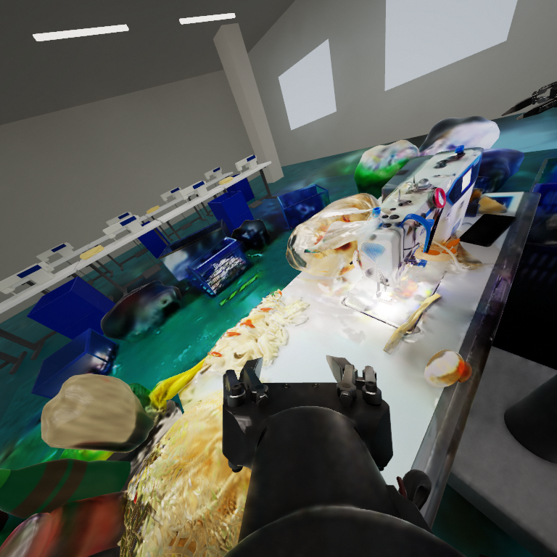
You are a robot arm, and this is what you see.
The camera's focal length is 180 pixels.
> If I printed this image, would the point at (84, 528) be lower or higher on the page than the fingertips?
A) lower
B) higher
A) lower
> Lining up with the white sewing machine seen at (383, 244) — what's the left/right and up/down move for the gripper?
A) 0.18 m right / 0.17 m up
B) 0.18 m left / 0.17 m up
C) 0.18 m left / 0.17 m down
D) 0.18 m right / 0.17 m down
A) 0.18 m right / 0.17 m up
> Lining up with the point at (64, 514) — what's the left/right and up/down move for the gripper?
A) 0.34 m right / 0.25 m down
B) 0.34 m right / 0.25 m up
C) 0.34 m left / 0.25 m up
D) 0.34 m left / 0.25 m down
D) 0.34 m left / 0.25 m down
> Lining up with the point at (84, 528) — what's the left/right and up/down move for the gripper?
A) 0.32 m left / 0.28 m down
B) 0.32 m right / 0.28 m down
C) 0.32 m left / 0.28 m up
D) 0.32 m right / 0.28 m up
A) 0.32 m left / 0.28 m down
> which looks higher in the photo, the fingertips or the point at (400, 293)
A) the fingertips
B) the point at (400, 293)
B) the point at (400, 293)
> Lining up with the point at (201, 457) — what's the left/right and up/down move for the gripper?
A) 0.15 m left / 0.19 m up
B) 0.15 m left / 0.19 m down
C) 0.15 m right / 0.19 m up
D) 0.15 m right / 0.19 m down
B) 0.15 m left / 0.19 m down
